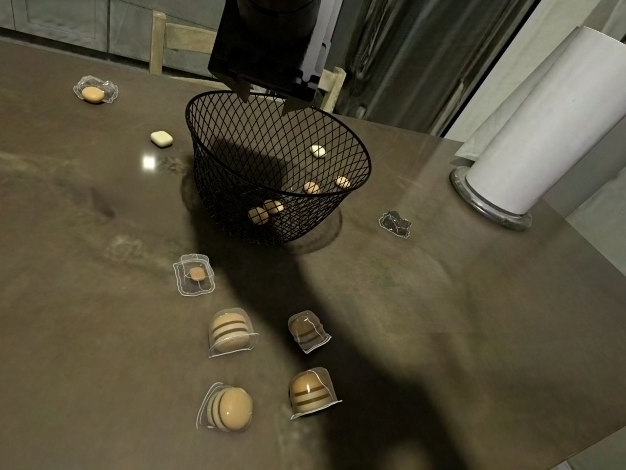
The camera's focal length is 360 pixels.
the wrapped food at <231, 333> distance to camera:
27.6cm
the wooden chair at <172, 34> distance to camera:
70.7cm
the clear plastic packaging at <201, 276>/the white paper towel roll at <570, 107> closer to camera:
the clear plastic packaging
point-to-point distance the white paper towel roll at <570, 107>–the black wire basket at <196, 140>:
56.2cm
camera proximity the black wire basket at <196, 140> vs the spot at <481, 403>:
the black wire basket at <196, 140>
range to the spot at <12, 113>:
39.2cm
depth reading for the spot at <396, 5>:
111.2cm
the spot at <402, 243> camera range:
50.7cm
